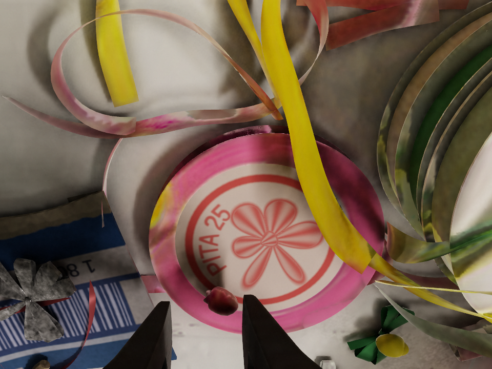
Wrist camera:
The left/right displacement of the ribbon spool @ x=454, y=37 relative to the tool tip is 6 centimeters right.
To reach the green bow @ x=391, y=316, the hand has to go right.
Lining the jaws up with the silver bow @ x=49, y=275 requires a translation of 5 centimeters left and 1 centimeter up.
The fingertips would draw even with the silver bow @ x=49, y=275 after a forward move of 1 centimeter.
To grasp the spot at pixel x=161, y=191, the jaws have to slide left.
